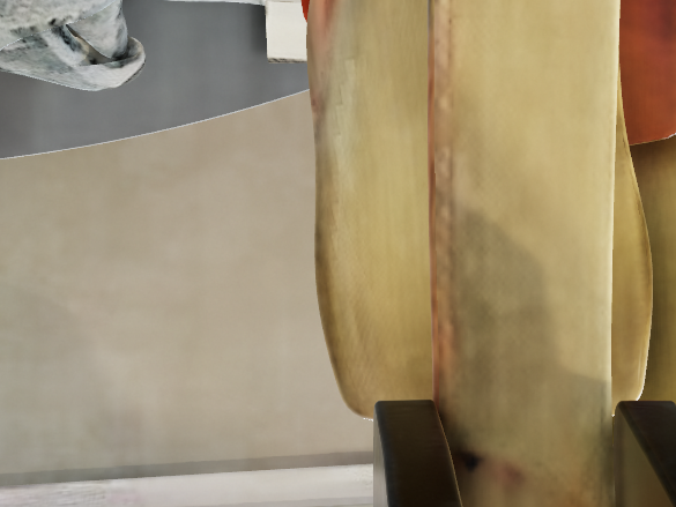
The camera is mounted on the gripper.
range to the surface at <28, 404>: 91.4 cm.
farther target (the surface at <541, 174>, the surface at <54, 169>): The surface at <54, 169>.
3D distance between the surface at <194, 75> and the surface at <108, 102>: 4.7 cm.
the surface at <194, 75> distance to camera: 60.6 cm.
camera range to the surface at <108, 102>: 62.4 cm.
